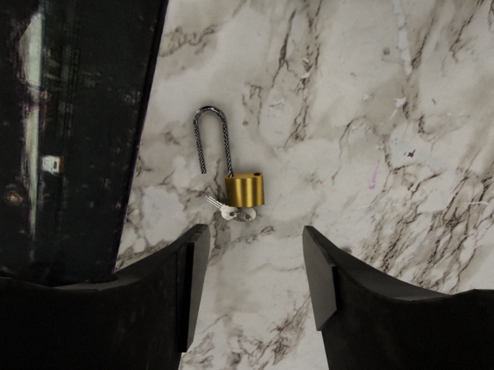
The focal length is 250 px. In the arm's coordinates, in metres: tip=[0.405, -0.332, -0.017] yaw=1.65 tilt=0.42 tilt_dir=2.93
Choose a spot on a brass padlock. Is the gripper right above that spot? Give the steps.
Brass padlock: pixel (251, 183)
Going straight down, the gripper lands at: (247, 183)
Error right in the picture ≈ 0.004 m
Error up in the picture ≈ 0.000 m
Picture right, in the arm's axes = (cos(yaw), sin(yaw)) = (cos(1.65), sin(1.65)) = (-0.079, 0.997)
Picture up, in the arm's axes = (-sin(yaw), cos(yaw)) = (-0.997, -0.079)
Move = error right × picture right + error up × picture up = 0.004 × (-0.079, 0.997) + 0.000 × (-0.997, -0.079) = (0.000, 0.004) m
Target = tip + move = (0.405, -0.332) + (0.000, 0.004) = (0.405, -0.328) m
Length of the move = √(0.000² + 0.004²) = 0.004 m
Lined up (within 0.02 m)? 0.004 < 0.02, so yes
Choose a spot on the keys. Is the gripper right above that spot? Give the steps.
Keys: pixel (240, 213)
Going straight down, the gripper lands at: (247, 183)
Error right in the picture ≈ -0.006 m
Error up in the picture ≈ -0.029 m
Picture right, in the arm's axes = (cos(yaw), sin(yaw)) = (cos(1.65), sin(1.65)) = (-0.079, 0.997)
Picture up, in the arm's axes = (-sin(yaw), cos(yaw)) = (-0.997, -0.079)
Move = error right × picture right + error up × picture up = -0.006 × (-0.079, 0.997) + (-0.029) × (-0.997, -0.079) = (0.029, -0.004) m
Target = tip + move = (0.405, -0.332) + (0.029, -0.004) = (0.434, -0.336) m
Length of the move = √(0.029² + (-0.004)²) = 0.029 m
Lined up (within 0.02 m)? 0.029 ≥ 0.02, so no
